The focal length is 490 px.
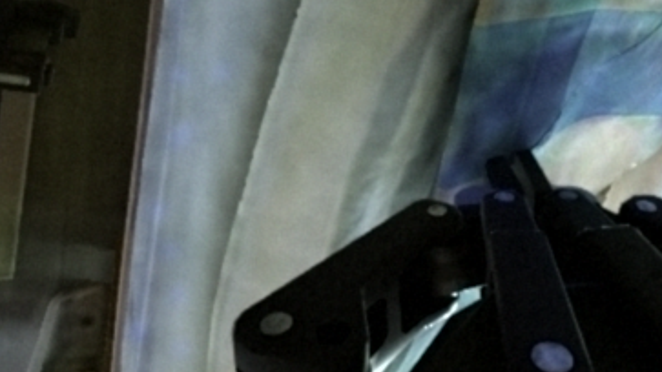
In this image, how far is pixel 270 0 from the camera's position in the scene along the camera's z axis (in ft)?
0.54

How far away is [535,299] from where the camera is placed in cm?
8.1

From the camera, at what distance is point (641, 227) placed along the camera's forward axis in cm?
10.7

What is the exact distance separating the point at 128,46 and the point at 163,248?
1119 millimetres

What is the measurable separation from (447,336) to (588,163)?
0.474 feet

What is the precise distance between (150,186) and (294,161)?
14.6 cm

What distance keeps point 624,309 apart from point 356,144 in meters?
0.10

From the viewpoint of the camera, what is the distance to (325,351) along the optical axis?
0.09 metres

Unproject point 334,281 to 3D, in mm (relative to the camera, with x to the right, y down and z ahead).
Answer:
(2, 18, 100)

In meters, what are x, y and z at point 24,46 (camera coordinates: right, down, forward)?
(-0.192, -0.094, 0.351)

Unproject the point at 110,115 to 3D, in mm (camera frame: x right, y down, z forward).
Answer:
(-522, -189, 1328)

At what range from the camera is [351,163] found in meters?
0.17

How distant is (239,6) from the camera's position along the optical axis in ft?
0.56

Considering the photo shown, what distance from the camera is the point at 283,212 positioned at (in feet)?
0.59

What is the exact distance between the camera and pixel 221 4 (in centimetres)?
17.3

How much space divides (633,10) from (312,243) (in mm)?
136

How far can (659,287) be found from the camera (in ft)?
0.26
